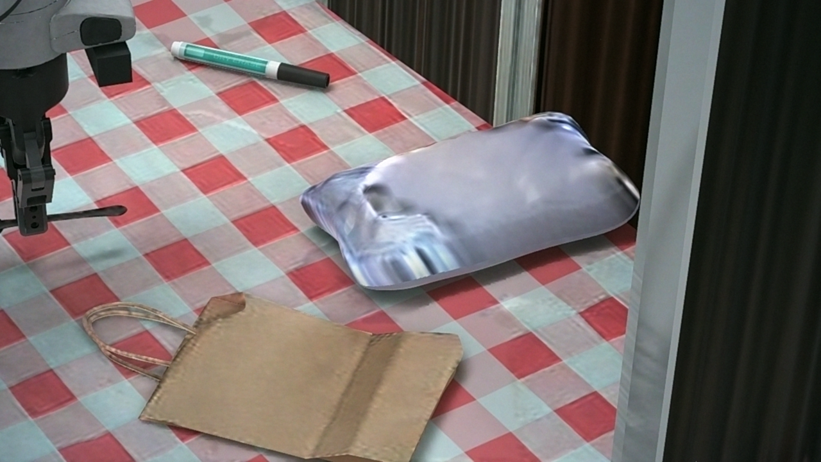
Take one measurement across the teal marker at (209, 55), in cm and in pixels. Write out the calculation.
Actual size ≈ 10.0 cm
Edges: (171, 48), (277, 70)
Size in the image = sqrt((277 - 171)^2 + (70 - 48)^2) = 108 px
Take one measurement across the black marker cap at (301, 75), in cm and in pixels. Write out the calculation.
Actual size ≈ 4.7 cm
Edges: (277, 70), (329, 81)
Size in the image = sqrt((329 - 277)^2 + (81 - 70)^2) = 53 px
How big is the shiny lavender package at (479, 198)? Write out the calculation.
Actual size ≈ 23.6 cm
Edges: (338, 241), (611, 160)
Size in the image = sqrt((611 - 338)^2 + (241 - 160)^2) = 285 px
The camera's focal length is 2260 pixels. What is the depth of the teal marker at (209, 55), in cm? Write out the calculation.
Depth = focal length * actual size / size in the image = 2260 * 10.0 / 108 = 209.3 cm
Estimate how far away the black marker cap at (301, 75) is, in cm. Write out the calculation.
Depth = focal length * actual size / size in the image = 2260 * 4.7 / 53 = 200.4 cm
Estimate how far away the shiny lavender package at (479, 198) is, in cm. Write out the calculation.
Depth = focal length * actual size / size in the image = 2260 * 23.6 / 285 = 187.1 cm
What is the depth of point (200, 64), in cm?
200.0
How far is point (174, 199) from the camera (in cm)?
184.5
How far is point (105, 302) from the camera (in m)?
1.741
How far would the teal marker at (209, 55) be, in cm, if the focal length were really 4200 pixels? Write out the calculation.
Depth = focal length * actual size / size in the image = 4200 * 10.0 / 108 = 388.9 cm
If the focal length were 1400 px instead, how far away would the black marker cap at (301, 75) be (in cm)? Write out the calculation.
Depth = focal length * actual size / size in the image = 1400 * 4.7 / 53 = 124.2 cm
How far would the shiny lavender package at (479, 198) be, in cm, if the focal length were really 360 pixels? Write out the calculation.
Depth = focal length * actual size / size in the image = 360 * 23.6 / 285 = 29.8 cm
